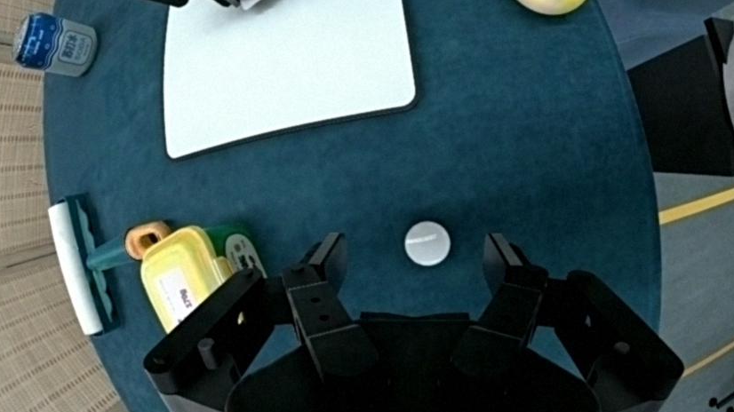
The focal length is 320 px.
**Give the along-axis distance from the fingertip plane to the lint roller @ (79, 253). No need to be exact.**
2 inches

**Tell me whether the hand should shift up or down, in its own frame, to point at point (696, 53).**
up

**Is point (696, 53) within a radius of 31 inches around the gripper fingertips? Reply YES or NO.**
YES

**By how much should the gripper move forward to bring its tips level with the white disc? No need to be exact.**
2 inches

